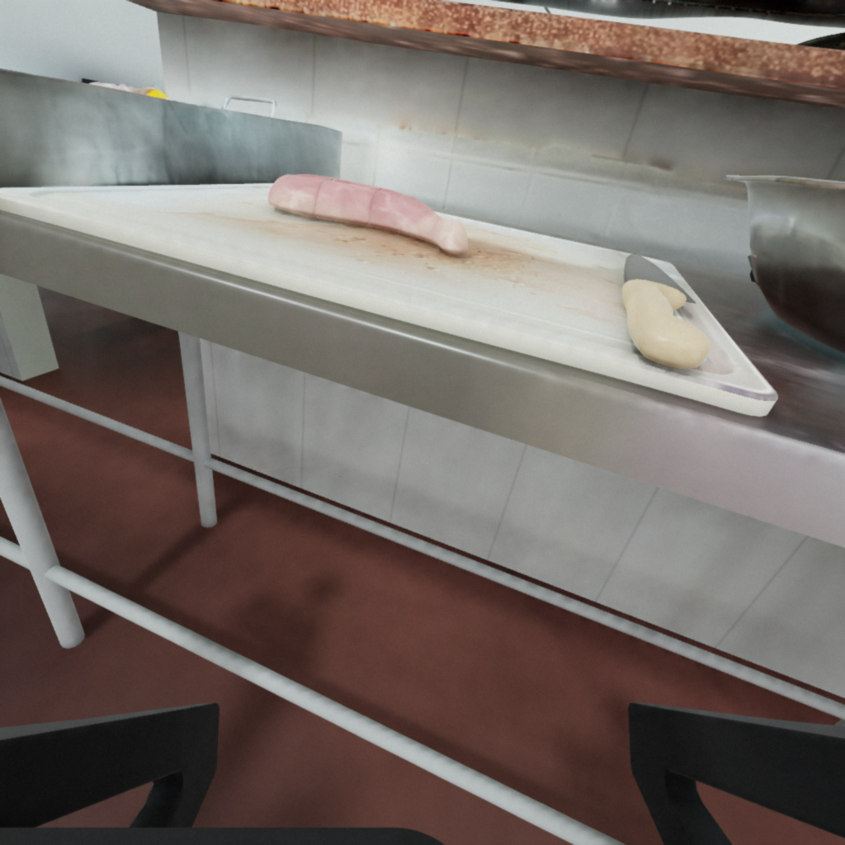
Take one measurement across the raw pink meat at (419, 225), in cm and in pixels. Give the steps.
True size ≈ 2.8 cm
Edge pixels: (415, 237), (426, 205)
Size in the image = √((426 − 415)² + (237 − 205)²) = 34 px
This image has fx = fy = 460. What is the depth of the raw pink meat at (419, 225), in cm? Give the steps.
Depth = focal length × true size / size in the image = 460 × 2.8 / 34 = 37.9 cm
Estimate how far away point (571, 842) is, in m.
0.602
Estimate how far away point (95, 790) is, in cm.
6.4
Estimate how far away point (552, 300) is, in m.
0.301
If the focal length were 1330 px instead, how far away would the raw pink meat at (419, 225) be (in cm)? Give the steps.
Depth = focal length × true size / size in the image = 1330 × 2.8 / 34 = 109.5 cm
